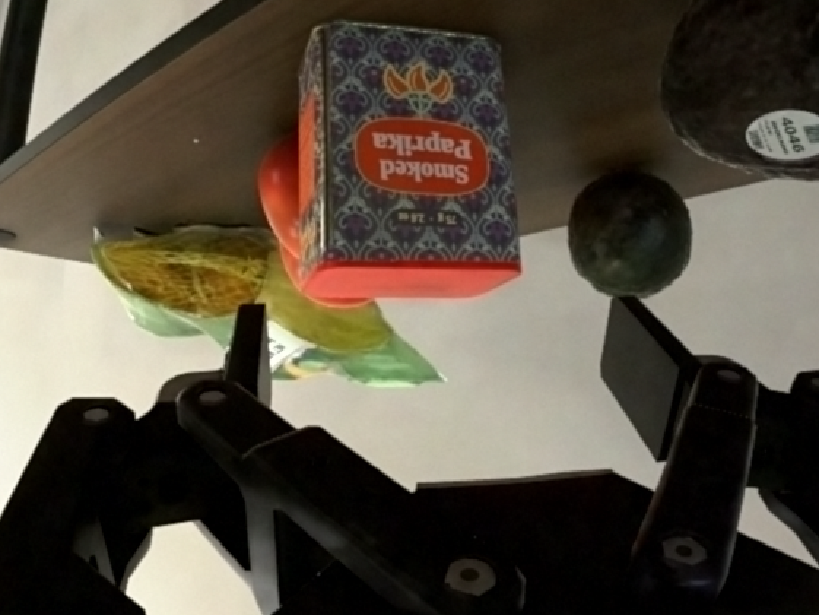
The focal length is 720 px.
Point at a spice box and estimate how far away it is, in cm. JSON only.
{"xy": [370, 130], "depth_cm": 20.8}
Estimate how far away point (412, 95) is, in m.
0.21
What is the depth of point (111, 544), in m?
0.11
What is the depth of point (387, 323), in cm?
44.9
